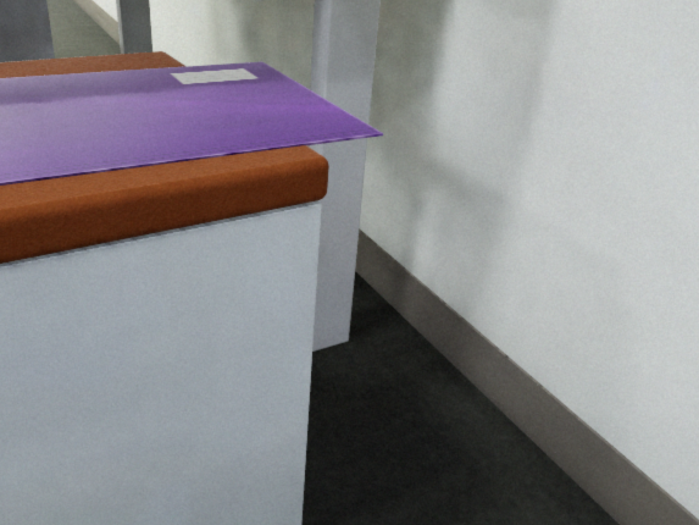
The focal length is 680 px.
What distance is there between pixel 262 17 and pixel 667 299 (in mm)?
1159

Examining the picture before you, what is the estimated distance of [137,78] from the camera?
62.7cm

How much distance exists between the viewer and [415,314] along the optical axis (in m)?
1.216

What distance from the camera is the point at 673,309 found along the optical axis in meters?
0.763

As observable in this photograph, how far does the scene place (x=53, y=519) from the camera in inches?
20.11

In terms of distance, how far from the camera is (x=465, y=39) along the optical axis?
98.0 cm

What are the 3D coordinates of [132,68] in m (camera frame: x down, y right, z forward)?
(-0.192, -0.216, 0.669)

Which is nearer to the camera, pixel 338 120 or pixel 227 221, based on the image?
pixel 227 221

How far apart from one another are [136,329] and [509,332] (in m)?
0.674

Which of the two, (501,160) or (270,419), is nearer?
(270,419)

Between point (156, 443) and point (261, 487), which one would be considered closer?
point (156, 443)

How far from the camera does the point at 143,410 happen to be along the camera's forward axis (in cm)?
50.9

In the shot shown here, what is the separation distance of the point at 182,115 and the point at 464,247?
2.048ft

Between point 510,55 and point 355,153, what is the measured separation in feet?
0.835

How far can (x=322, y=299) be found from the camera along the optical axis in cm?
110.8

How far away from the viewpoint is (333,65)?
915 mm

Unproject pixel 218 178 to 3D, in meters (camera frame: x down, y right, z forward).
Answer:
(-0.056, -0.087, 0.451)
